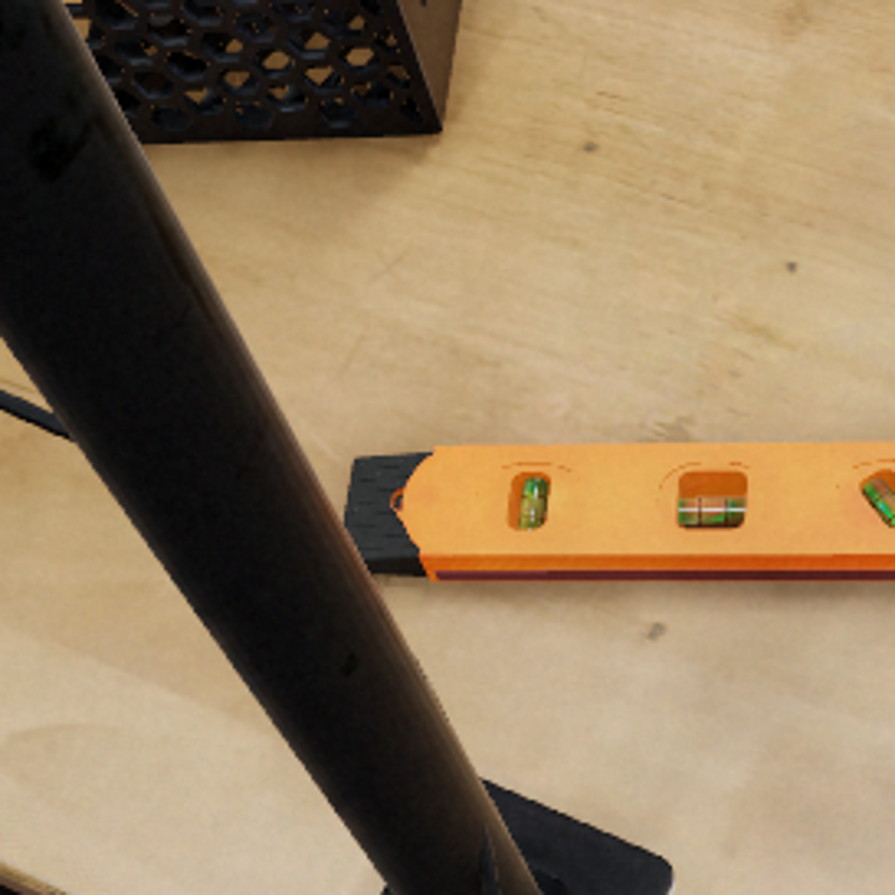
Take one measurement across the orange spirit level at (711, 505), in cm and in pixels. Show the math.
Real size: about 4.4 cm
Edges: (711, 443), (711, 580)
Size in the image = 580 - 443 = 137 px
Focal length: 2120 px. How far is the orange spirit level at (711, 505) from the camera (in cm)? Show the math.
Distance from the camera = focal length * real size / size in the image = 2120 * 4.4 / 137 = 68.1 cm
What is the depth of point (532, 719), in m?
0.656
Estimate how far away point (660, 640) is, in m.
0.663
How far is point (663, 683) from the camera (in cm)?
65.6
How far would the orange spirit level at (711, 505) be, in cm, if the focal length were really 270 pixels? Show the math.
Distance from the camera = focal length * real size / size in the image = 270 * 4.4 / 137 = 8.7 cm
